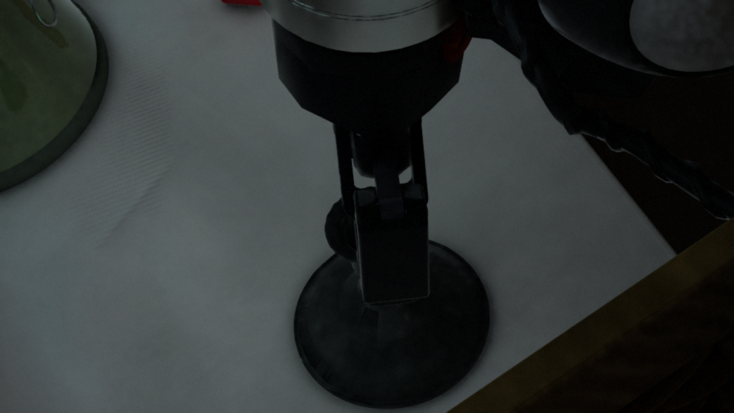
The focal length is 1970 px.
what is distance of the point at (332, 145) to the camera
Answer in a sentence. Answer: The distance between the lens and the point at (332, 145) is 100.7 cm.
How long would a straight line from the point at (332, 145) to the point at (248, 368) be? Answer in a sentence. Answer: Measured in 3D, the distance from the point at (332, 145) to the point at (248, 368) is 13.3 cm.
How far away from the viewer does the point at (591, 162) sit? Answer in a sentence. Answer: The camera's distance to the point at (591, 162) comes out to 98.2 cm.
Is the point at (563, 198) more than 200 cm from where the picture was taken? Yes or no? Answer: No.
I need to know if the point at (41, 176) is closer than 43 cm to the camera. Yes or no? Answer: No.
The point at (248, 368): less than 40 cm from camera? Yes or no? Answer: No.
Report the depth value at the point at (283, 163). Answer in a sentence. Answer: The camera sees the point at (283, 163) at a depth of 100.4 cm.
